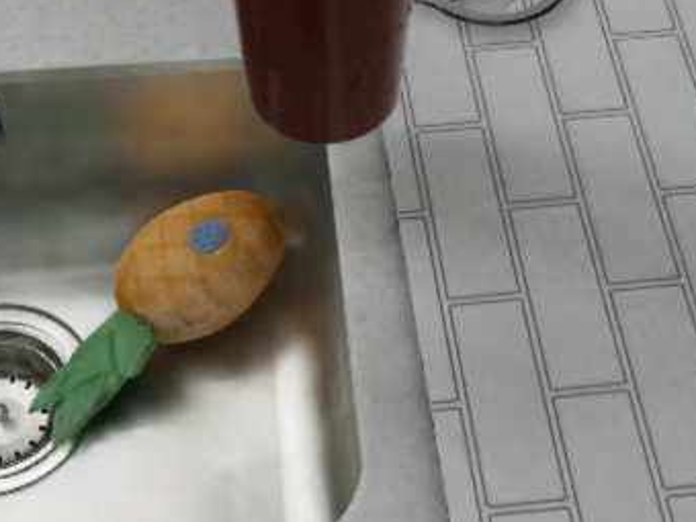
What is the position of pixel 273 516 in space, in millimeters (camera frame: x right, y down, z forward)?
(-40, 134, 743)

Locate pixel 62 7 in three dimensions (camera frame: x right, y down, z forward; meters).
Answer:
(-0.153, -0.136, 0.731)

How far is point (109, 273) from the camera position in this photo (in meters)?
0.820

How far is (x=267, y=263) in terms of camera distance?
0.763m

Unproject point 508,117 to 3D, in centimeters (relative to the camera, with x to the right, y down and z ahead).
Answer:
(8.0, -7.1, 69.1)

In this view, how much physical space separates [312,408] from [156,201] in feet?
0.516

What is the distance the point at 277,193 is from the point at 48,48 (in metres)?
0.173

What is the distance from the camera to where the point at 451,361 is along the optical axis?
61.8cm

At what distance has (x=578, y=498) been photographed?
1.921 feet

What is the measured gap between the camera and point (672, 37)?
72.2cm

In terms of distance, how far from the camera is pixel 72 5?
28.82 inches

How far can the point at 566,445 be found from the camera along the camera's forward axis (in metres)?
0.598

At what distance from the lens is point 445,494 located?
0.586 meters

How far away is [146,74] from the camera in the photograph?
720 millimetres
